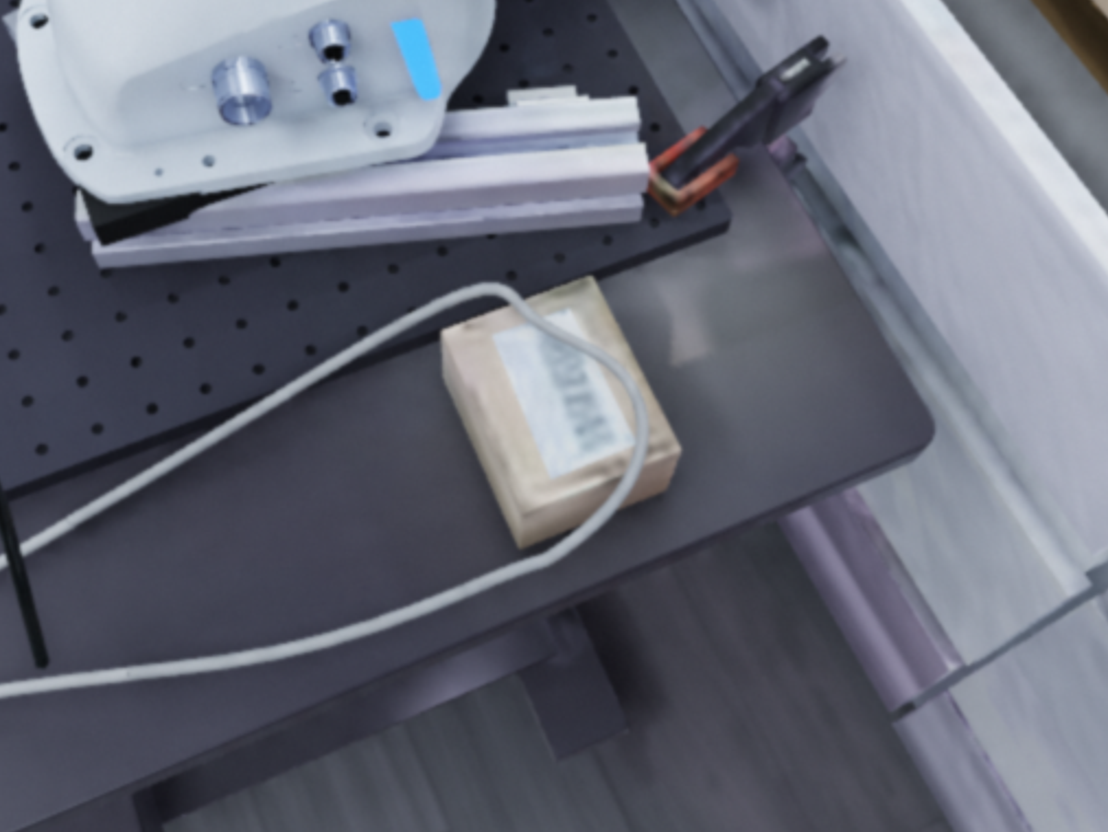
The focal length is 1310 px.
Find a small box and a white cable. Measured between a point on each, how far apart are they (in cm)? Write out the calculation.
Small box: at (546, 395), depth ≈ 56.1 cm
White cable: at (228, 425), depth ≈ 57.8 cm
Offset across the image ≈ 14.0 cm
Depth offset = 57.8 - 56.1 = 1.7 cm
Distance = sqrt(offset across the image^2 + depth offset^2) = sqrt(14.0^2 + 1.7^2) = 14.1 cm
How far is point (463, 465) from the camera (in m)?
0.601
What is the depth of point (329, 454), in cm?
60.2
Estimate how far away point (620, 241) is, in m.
0.639
